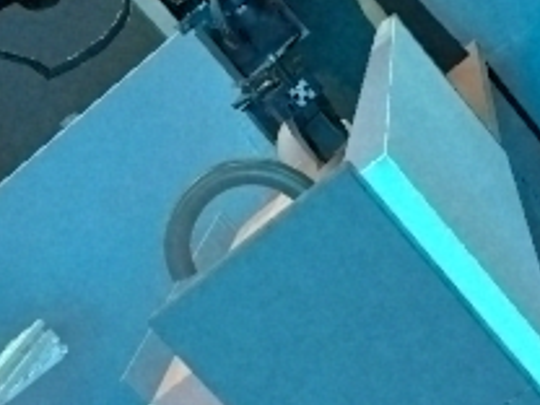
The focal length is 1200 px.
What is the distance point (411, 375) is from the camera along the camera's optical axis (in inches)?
16.07

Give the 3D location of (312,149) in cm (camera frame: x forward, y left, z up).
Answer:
(64.6, -2.3, 2.9)

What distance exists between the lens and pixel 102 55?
2.16m

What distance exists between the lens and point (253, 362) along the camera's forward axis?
0.41 meters

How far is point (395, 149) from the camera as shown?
42.0 centimetres

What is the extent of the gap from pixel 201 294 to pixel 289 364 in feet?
0.13

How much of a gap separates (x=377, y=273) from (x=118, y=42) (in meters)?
1.80

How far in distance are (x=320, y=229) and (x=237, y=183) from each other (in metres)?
0.19

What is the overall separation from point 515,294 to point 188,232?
0.21 metres

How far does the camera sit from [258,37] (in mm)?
661

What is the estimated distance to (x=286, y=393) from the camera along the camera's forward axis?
0.42m

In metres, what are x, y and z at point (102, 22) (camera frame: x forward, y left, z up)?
(2.139, 0.288, 0.313)

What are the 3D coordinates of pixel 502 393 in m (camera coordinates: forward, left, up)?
(0.406, -0.080, -0.066)

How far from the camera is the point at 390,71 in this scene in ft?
1.78

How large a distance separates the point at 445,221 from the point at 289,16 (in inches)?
11.22

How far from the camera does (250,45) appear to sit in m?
0.66

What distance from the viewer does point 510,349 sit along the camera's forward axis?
41.2 cm
